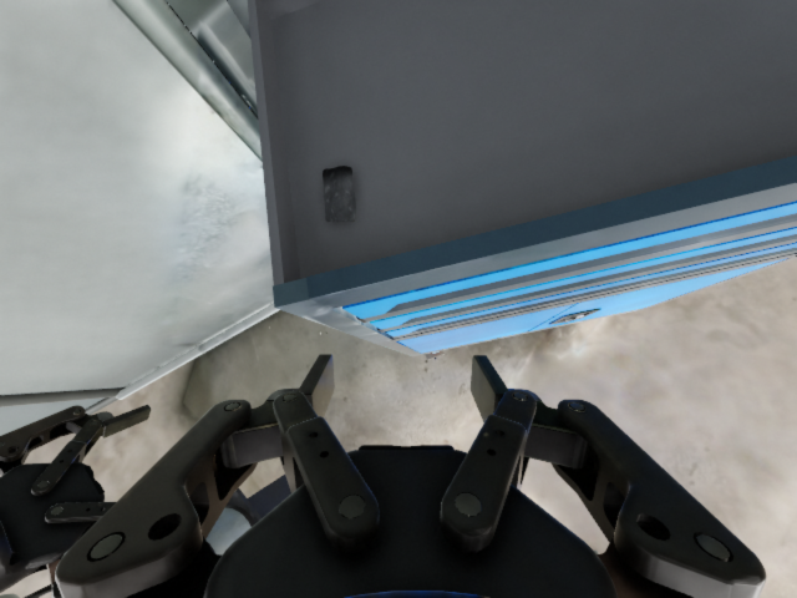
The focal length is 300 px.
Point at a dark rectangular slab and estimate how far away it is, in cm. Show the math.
Pixel: (345, 199)
Endpoints: (324, 195), (354, 193)
Apparent span = √((354 - 324)² + (195 - 193)²) = 30 px
Physical span ≈ 3.3 cm
Depth = focal length × physical span / apparent span = 300 × 3.3 / 30 = 33.0 cm
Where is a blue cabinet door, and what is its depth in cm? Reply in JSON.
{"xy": [584, 310], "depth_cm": 72.8}
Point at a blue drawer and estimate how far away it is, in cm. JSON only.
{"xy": [627, 268], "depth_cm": 37.5}
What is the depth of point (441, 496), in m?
0.077
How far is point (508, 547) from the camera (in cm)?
6.6
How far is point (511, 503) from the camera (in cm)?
7.5
